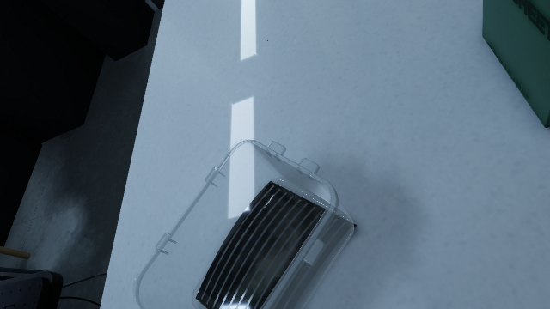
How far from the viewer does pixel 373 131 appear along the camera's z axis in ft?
1.137

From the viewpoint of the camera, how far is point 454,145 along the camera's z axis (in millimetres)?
303

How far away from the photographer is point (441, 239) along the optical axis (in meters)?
0.273

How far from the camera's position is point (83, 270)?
68.01 inches

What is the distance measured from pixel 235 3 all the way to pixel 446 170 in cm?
45.0

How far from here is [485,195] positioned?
0.273 meters

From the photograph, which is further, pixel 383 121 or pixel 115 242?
pixel 115 242

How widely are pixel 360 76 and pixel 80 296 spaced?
1.808 meters

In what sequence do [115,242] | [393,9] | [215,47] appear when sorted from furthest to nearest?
[215,47] > [115,242] > [393,9]

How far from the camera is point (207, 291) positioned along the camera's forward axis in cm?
34.4

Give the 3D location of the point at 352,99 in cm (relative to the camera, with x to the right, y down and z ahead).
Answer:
(8.5, -6.0, 37.7)

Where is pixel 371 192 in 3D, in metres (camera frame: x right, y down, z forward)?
(0.089, 0.035, 0.318)

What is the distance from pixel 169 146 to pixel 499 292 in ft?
1.338

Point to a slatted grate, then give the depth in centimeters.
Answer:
(245, 251), 34.5 centimeters

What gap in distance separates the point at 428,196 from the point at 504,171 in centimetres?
6.1

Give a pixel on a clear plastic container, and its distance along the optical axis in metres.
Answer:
[223,210], 0.340 metres

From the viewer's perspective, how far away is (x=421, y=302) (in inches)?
10.22

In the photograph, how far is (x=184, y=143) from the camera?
1.558 feet

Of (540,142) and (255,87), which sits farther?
(255,87)
